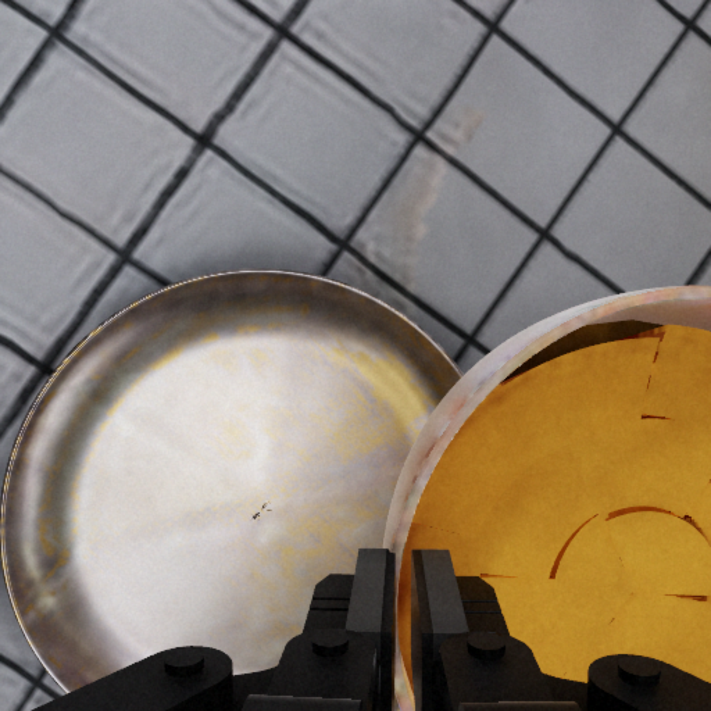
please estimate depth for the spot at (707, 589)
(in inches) ~6.9 in
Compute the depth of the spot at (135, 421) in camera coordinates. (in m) ~0.233 m
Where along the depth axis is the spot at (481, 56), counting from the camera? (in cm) ~24.0 cm
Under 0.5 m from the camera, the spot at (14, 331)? yep
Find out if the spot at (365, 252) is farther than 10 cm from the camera yep
